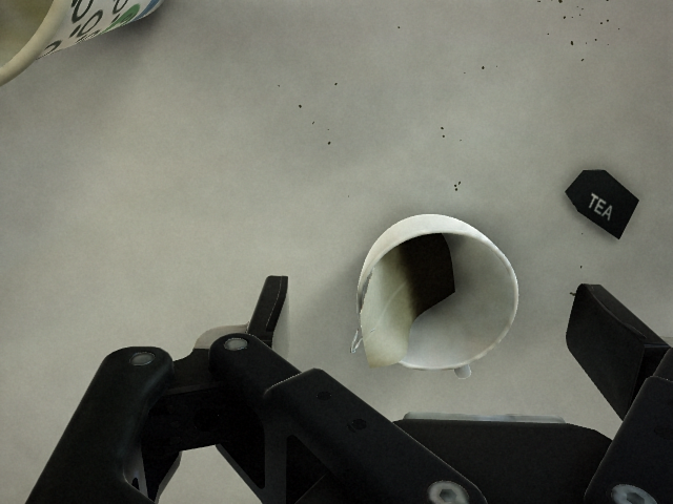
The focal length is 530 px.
- The small white cup at pixel [471, 312]: still ahead of the fingertips after they advance 4 inches in the direction they face?
1) No 2) Yes
- 1) No
- How far are the fingers' ends from the point at [575, 385]?
1) 10.0 inches 2) 2.1 inches 3) 6.0 inches 4) 3.6 inches
- 3) 6.0 inches
- Identify whether the small white cup at pixel [471, 312] is left or right of the gripper in the image.
1) right 2) left
- 1) right
- Gripper-frame vertical error to the small white cup at pixel [471, 312]?
1) down 1.4 inches 2) up 1.4 inches
- 1) down 1.4 inches
- The point at [23, 245]: nearer than 6 inches to the end effector's fingertips?
1) Yes 2) No
- 2) No
- Along the gripper's forward direction, how far do the fingertips have left to the point at [123, 308]?
1) 3.1 inches 2) 1.4 inches
- 1) 3.1 inches
- How far does the point at [123, 308] sit to either side of the jaws?
1) left 5.3 inches 2) right 5.3 inches
- 1) left 5.3 inches
- In the wrist-mounted camera's picture, how far above or below the tool's aim does the point at [123, 308] appear?
1) down 2.0 inches 2) up 2.0 inches
- 1) down 2.0 inches
